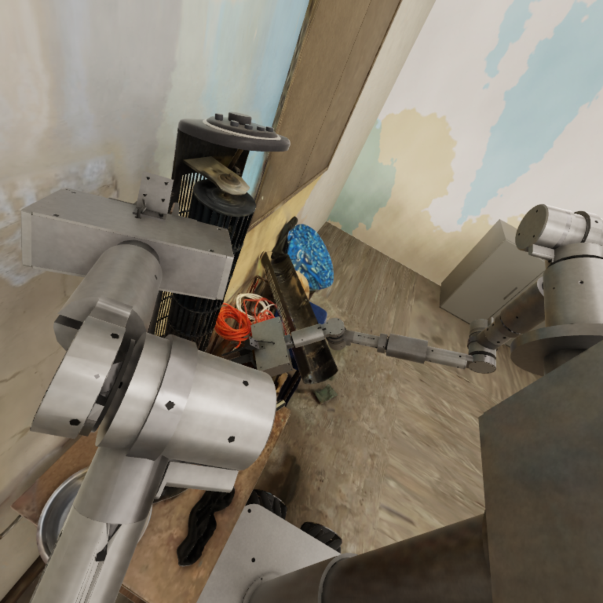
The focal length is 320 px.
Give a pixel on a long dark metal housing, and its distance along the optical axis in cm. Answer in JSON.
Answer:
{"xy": [283, 279], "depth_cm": 161.2}

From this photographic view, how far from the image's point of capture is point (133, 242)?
24.6cm

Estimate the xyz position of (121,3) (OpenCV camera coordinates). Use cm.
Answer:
(-20.6, -34.1, 37.1)

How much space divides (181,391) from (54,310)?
0.53 meters

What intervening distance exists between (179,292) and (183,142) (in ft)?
0.89

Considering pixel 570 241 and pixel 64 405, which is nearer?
pixel 64 405

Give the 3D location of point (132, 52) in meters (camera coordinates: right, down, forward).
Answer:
(-0.217, -0.319, 0.417)

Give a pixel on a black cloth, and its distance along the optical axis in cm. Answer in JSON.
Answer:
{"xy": [211, 502], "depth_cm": 72.8}

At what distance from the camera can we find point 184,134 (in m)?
0.44

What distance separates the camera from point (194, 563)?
25.88 inches

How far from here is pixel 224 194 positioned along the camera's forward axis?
1.559 ft

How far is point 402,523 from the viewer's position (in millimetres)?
1617

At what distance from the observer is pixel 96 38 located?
0.37 metres

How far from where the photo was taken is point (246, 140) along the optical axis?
1.225 feet

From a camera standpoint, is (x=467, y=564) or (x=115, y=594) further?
(x=467, y=564)

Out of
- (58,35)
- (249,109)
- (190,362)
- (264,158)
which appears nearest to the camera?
(190,362)

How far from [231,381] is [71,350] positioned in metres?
0.07

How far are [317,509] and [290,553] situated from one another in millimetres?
428

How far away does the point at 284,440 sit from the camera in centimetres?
168.2
